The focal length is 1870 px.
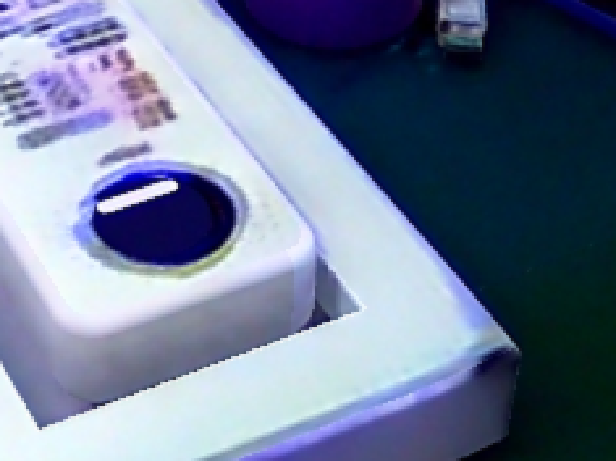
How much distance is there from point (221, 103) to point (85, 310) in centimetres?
10.1

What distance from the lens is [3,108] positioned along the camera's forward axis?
49.3 centimetres

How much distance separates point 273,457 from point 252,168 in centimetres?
8.5

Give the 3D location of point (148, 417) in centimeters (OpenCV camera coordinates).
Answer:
(-3.7, 4.3, 43.2)

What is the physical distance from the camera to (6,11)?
1.721 ft

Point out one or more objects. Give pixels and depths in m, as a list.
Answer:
- white cable (465, 37): 0.585 m

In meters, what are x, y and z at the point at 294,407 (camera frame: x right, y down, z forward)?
(-0.003, 0.041, 0.437)

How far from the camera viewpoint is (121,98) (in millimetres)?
498

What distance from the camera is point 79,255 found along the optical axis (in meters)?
0.453

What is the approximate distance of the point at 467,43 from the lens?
0.583 m

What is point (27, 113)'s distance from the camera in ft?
1.613

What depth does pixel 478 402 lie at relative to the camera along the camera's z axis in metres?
0.456

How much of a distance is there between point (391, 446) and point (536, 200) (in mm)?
121

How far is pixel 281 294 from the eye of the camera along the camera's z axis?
1.511ft
